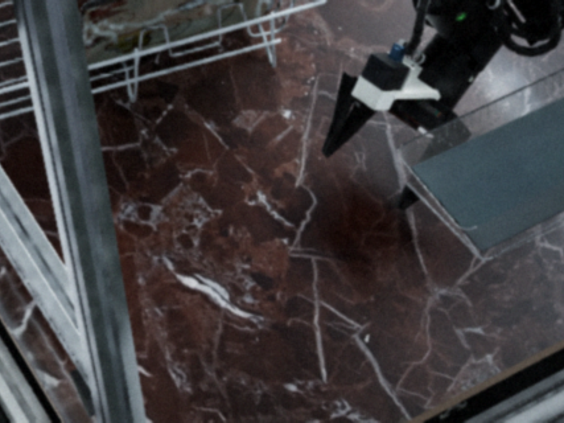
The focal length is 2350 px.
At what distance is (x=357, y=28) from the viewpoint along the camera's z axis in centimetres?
247.4

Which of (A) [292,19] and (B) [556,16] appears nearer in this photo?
(B) [556,16]

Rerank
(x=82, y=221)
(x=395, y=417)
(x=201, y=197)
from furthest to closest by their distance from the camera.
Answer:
(x=201, y=197) → (x=395, y=417) → (x=82, y=221)

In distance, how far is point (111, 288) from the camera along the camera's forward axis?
1.640 metres

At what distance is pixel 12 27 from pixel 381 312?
525 millimetres

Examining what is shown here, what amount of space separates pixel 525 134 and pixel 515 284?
0.334 meters

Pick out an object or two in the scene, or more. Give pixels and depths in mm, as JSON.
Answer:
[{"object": "white wire dish rack", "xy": [136, 60], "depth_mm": 2335}]

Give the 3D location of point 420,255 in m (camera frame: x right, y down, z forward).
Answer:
(0.137, 0.044, 2.312)

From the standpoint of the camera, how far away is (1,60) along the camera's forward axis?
8.077 ft

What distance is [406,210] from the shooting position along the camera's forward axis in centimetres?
234.2

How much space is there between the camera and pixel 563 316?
2.268 metres

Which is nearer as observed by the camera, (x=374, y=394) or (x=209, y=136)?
(x=374, y=394)

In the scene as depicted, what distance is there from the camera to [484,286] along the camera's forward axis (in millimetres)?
2290

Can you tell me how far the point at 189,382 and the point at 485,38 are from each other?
434mm

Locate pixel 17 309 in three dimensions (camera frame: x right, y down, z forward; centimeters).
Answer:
(-25.8, 9.6, 229.0)

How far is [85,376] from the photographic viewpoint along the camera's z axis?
1806 mm

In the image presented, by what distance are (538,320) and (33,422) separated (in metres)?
0.495

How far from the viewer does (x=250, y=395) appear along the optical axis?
2227 millimetres
